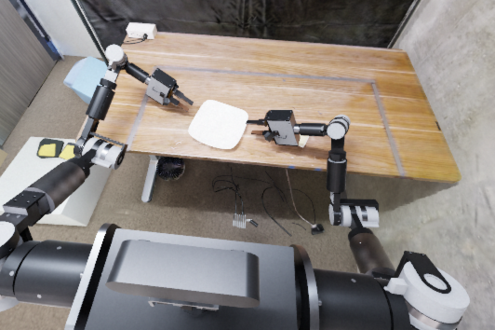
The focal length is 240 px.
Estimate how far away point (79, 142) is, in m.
0.809
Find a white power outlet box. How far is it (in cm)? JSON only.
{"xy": [133, 28], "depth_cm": 124.8}
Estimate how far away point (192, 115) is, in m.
1.026
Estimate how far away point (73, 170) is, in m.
0.683
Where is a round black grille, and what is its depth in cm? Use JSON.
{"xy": [169, 167], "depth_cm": 175.7}
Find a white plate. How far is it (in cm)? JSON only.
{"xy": [218, 122], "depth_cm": 100.1}
